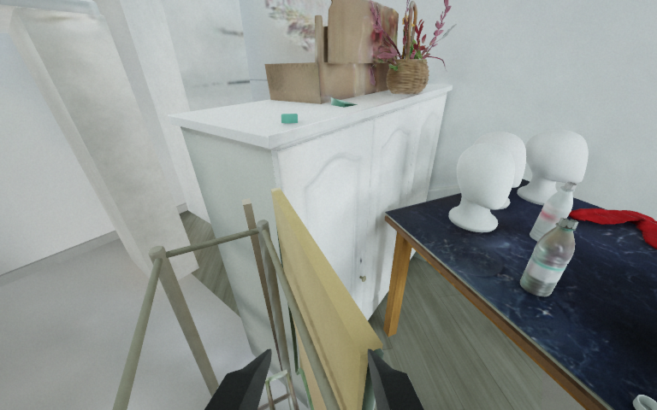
Which direction along each gripper axis, and how far, to get the fingertips on point 335,291?

1.1cm right / 1.4cm up / 6.8cm forward

Is the tool tip left of point 257,253? (Y/N)

N

Point 165,260 closer than 90cm to the fingertips? (Y/N)

Y

How far must the end effector move forward until its tips are level with point 257,253?

approx. 39.3cm

